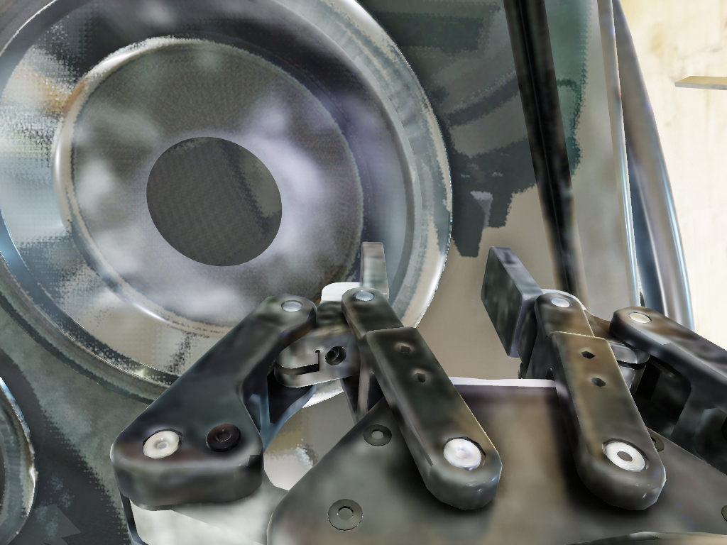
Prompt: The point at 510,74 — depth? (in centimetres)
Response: 15.9 centimetres

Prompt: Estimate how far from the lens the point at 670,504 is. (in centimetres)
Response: 7.6 centimetres

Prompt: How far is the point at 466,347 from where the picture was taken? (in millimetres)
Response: 207 millimetres

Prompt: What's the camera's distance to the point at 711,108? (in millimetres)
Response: 1040 millimetres

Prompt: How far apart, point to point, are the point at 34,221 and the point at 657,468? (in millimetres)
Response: 218 millimetres

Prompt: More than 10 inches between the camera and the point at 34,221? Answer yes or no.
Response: no

